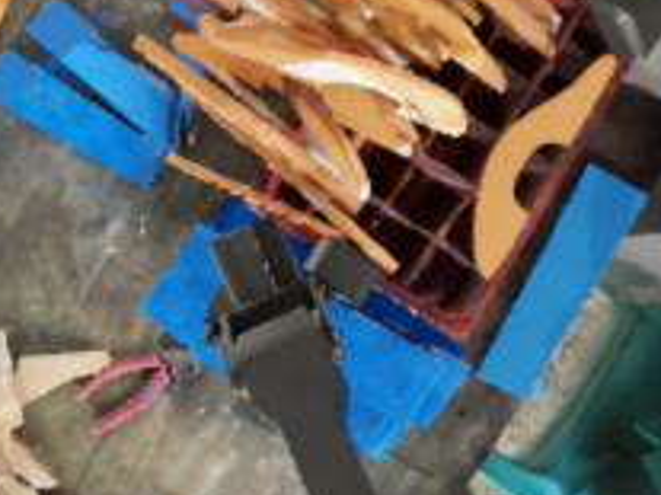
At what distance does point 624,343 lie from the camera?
3.606ft

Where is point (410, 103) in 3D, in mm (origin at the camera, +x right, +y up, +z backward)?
(77, 142, -788)

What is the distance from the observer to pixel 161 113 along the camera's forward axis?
954 millimetres

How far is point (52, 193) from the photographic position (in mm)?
973

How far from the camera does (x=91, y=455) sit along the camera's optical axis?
96.5 cm

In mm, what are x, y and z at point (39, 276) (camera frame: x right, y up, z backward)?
(-364, -31, -971)

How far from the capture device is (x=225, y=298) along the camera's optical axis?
702mm

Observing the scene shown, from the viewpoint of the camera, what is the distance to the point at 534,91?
84.5cm

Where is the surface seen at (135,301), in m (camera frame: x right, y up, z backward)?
(-0.237, -0.063, -0.967)

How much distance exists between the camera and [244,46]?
2.324ft

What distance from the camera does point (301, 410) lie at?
523mm

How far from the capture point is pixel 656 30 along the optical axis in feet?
1.581
